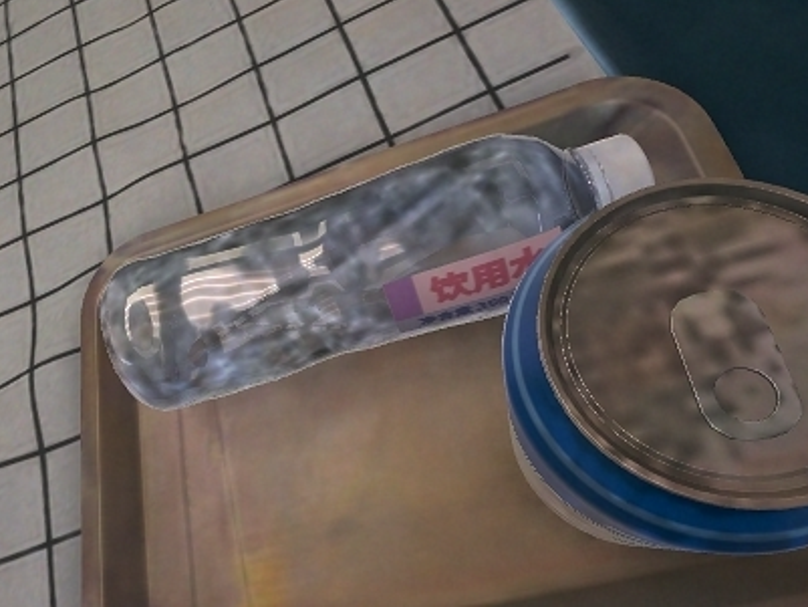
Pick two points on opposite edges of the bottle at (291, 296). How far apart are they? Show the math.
Physical size ≈ 15.9 cm
Edge pixels: (111, 361), (596, 187)
Size in pixels = sqrt((596 - 111)^2 + (361 - 187)^2) = 515 px
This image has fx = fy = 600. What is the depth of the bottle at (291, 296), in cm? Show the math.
Distance = focal length * physical size / size in pixels = 600 * 15.9 / 515 = 18.5 cm
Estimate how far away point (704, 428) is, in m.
0.089
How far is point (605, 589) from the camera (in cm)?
17.3
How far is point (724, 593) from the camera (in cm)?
16.0
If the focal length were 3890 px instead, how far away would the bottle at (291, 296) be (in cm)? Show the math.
Distance = focal length * physical size / size in pixels = 3890 * 15.9 / 515 = 120.1 cm
